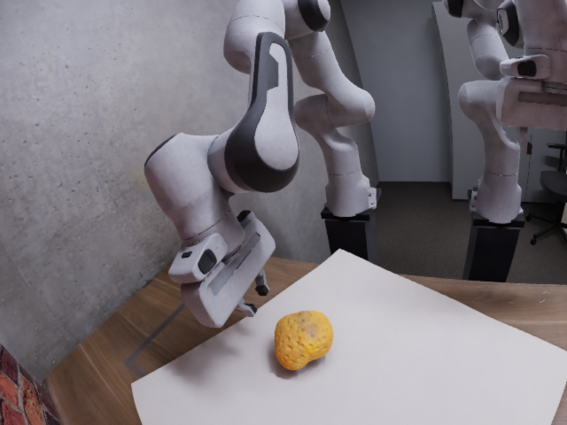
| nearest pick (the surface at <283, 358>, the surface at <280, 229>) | The surface at <283, 358> |
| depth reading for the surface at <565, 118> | 22.1 cm |
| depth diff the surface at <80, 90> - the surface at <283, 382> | 16.7 cm |
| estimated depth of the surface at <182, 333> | 56.9 cm |
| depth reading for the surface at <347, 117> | 70.4 cm |
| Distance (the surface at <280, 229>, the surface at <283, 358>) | 104.5 cm |
